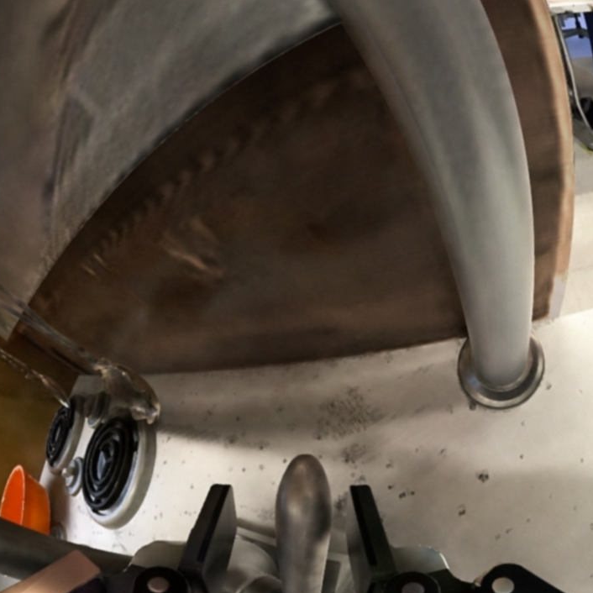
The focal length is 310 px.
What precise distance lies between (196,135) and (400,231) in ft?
0.243

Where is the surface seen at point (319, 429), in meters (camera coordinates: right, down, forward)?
(0.012, 0.073, 0.157)

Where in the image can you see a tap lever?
(296,592)

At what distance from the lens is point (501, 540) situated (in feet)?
0.245

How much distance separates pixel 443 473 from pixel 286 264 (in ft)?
0.374

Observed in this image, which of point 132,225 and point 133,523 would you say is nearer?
point 132,225

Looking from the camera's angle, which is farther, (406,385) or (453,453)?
(406,385)

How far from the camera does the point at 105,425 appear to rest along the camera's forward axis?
0.825 feet

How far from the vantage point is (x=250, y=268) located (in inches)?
5.12

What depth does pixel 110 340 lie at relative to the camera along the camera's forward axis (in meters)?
0.245

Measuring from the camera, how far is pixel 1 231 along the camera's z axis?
10.2cm

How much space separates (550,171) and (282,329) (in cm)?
14.3

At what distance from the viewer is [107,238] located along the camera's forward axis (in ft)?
0.430

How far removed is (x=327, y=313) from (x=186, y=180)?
87 millimetres

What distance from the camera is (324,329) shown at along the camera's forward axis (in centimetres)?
15.8

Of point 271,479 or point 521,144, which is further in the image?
point 271,479

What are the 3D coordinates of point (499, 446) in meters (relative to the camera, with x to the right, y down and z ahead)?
(0.086, 0.064, 0.100)

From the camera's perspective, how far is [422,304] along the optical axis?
12.8 cm
